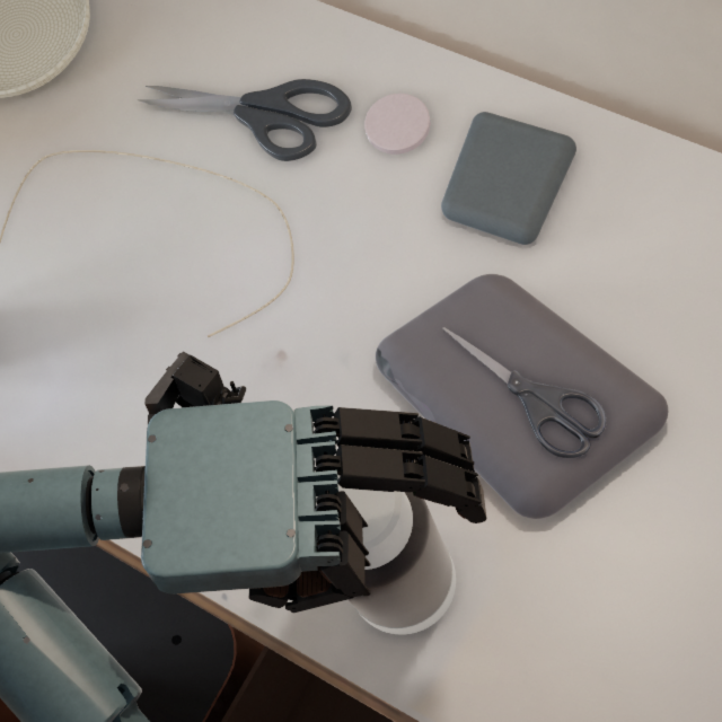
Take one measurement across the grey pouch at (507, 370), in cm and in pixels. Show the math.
True size ≈ 21.3 cm
Edge pixels: (440, 300), (606, 472)
Size in the image = √((606 − 440)² + (472 − 300)²) = 239 px
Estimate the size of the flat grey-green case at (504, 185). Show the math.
True size ≈ 11.8 cm
Edge pixels: (487, 233), (528, 124)
Size in the image = √((528 − 487)² + (233 − 124)²) = 116 px
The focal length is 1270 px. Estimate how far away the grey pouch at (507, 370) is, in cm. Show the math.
Depth = focal length × true size / size in the image = 1270 × 21.3 / 239 = 113.2 cm
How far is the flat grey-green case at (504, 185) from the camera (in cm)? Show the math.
Depth = focal length × true size / size in the image = 1270 × 11.8 / 116 = 129.2 cm
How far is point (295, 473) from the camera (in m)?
0.738
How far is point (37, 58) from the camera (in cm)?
140.0
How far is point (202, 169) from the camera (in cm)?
131.0
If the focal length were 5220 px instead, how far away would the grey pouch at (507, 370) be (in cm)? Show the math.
Depth = focal length × true size / size in the image = 5220 × 21.3 / 239 = 465.2 cm
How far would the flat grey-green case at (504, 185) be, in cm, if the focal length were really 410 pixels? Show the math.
Depth = focal length × true size / size in the image = 410 × 11.8 / 116 = 41.7 cm
